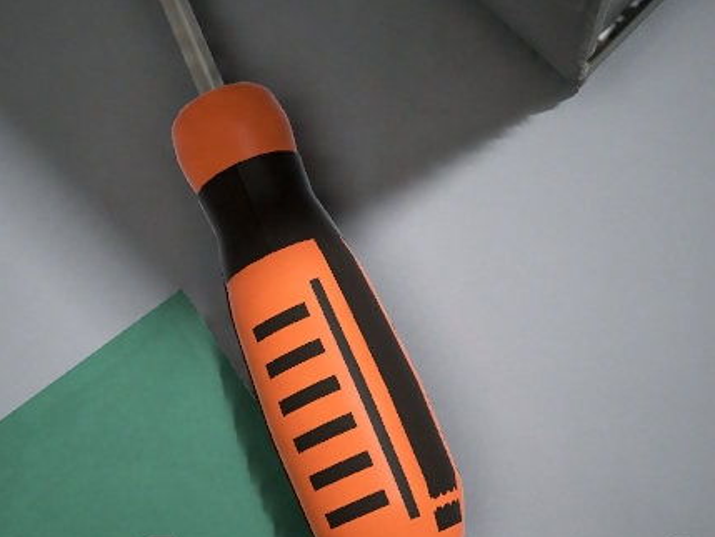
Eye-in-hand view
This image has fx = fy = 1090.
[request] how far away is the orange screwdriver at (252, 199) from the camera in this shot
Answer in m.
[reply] 0.213 m
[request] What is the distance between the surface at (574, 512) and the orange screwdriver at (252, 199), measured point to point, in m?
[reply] 0.091 m
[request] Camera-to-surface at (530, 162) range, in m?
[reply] 0.232 m
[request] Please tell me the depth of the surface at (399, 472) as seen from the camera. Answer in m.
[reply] 0.196 m
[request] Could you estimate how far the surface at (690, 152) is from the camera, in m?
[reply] 0.229 m
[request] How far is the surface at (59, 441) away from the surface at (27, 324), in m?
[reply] 0.027 m
